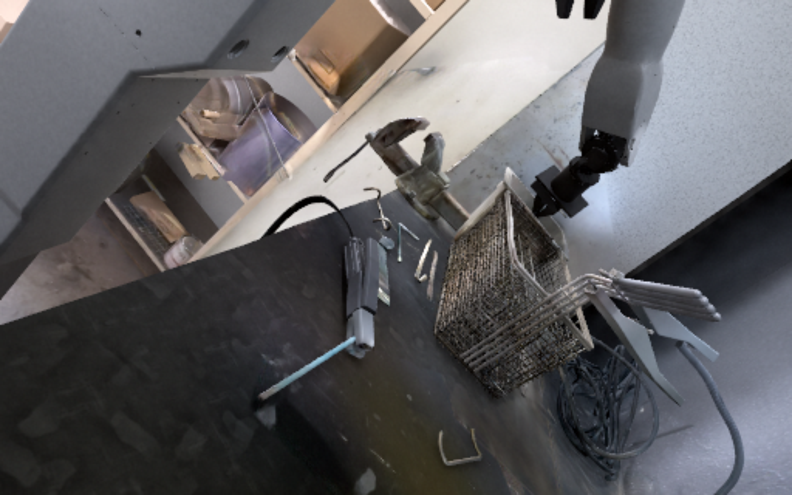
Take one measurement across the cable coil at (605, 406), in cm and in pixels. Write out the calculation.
Real size ≈ 15.5 cm
Edge pixels: (567, 438), (641, 377)
Apparent size = √((641 − 567)² + (438 − 377)²) = 96 px
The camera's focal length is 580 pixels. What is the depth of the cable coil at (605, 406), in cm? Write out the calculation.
Distance from the camera = focal length × real size / apparent size = 580 × 15.5 / 96 = 93.6 cm
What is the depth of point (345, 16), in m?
1.58
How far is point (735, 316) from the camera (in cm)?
120.5
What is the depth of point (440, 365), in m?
0.73
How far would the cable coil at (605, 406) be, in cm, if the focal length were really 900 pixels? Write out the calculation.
Distance from the camera = focal length × real size / apparent size = 900 × 15.5 / 96 = 145.3 cm
